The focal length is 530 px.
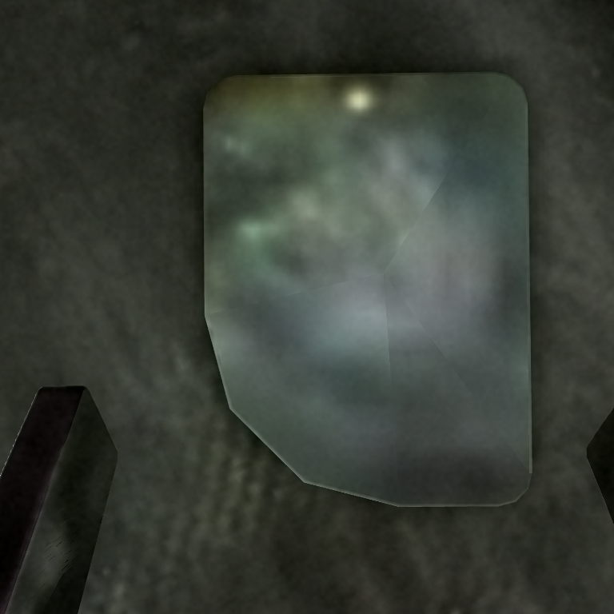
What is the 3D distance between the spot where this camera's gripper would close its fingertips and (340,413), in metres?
0.02

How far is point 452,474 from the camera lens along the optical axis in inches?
4.30

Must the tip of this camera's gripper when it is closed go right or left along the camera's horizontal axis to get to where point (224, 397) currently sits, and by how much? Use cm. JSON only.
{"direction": "left", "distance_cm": 2.8}

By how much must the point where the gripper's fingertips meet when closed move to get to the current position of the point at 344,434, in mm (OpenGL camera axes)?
(0, -16, -13)

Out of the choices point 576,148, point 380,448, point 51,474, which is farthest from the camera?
point 576,148

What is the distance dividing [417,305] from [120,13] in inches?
4.00

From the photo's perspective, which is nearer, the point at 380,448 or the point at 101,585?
the point at 380,448

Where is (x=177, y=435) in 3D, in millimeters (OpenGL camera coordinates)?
(-32, -31, -130)

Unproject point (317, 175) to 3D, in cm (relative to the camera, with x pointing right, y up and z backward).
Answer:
(0.2, 2.7, -11.0)

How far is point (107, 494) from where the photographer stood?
8.8 cm

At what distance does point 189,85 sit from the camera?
0.13m

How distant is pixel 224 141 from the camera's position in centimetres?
11.0

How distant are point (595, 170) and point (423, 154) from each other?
50mm

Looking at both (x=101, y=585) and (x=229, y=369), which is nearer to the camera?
(x=229, y=369)

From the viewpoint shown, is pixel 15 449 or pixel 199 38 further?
pixel 199 38

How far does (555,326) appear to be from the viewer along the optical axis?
0.13 metres

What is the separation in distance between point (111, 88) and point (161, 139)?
1.8 cm

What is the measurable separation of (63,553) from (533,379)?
106 millimetres

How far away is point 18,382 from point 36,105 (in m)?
0.07

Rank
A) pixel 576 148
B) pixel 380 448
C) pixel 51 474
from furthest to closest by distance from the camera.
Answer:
pixel 576 148 > pixel 380 448 > pixel 51 474

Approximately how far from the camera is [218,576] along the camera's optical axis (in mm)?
130

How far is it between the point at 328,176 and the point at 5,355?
90mm

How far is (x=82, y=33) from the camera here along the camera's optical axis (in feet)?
0.43

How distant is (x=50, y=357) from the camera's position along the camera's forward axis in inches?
5.14

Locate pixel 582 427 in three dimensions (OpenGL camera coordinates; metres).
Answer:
(0.067, -0.029, -0.129)

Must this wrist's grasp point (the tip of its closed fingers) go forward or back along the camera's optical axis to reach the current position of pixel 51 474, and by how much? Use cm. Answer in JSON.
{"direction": "back", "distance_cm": 2.8}

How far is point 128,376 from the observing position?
0.427 feet
